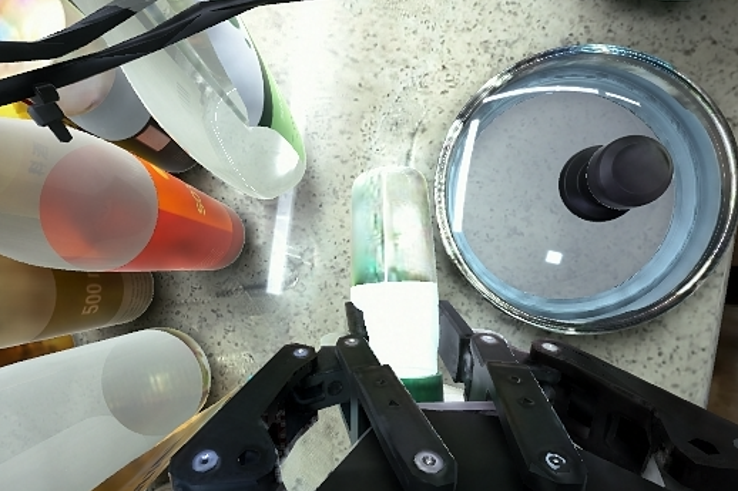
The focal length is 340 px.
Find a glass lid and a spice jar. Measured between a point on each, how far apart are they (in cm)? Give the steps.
Glass lid: pixel (583, 239), depth ≈ 22.1 cm
Spice jar: pixel (396, 201), depth ≈ 15.4 cm
Offset across the image ≈ 13.3 cm
Depth offset = 22.1 - 15.4 = 6.7 cm
Distance = sqrt(offset across the image^2 + depth offset^2) = sqrt(13.3^2 + 6.7^2) = 14.9 cm
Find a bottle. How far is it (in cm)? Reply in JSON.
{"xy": [94, 221], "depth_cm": 12.4}
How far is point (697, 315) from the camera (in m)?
0.250
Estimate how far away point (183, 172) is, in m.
0.284
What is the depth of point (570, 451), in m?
0.071
